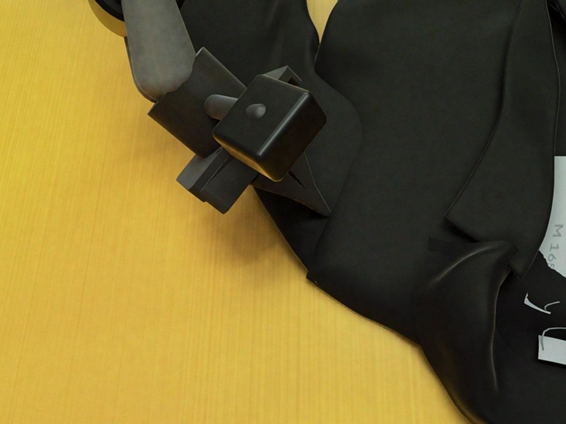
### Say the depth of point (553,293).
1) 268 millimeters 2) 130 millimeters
1)

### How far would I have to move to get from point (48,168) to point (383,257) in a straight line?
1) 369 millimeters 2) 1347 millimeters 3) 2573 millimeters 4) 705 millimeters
1)

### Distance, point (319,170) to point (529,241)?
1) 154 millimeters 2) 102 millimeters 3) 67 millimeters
1)

